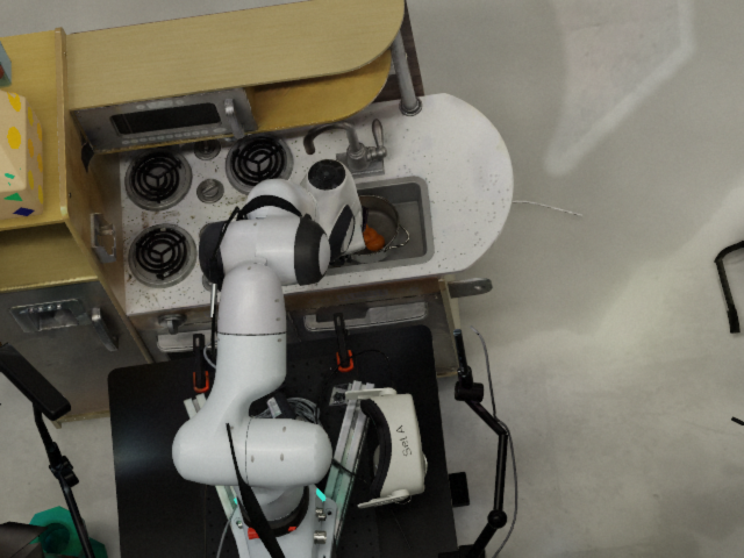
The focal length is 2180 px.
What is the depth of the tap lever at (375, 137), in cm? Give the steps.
Actual size ≈ 7.3 cm
Edge pixels: (372, 122), (379, 157)
Size in the image = √((379 - 372)² + (157 - 122)²) = 36 px
Distance = focal length · actual size / size in the image = 2180 · 7.3 / 36 = 442.1 cm
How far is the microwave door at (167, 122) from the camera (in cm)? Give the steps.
Actual size ≈ 31.0 cm
Edge pixels: (86, 134), (252, 111)
Size in the image = √((252 - 86)² + (134 - 111)²) = 168 px
Distance = focal length · actual size / size in the image = 2180 · 31.0 / 168 = 402.3 cm
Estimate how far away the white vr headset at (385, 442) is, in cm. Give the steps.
Actual size ≈ 20.3 cm
Edge pixels: (379, 388), (392, 502)
Size in the image = √((392 - 379)² + (502 - 388)²) = 115 px
Distance = focal length · actual size / size in the image = 2180 · 20.3 / 115 = 384.8 cm
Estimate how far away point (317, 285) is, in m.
4.174
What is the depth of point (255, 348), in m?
3.426
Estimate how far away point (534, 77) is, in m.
4.936
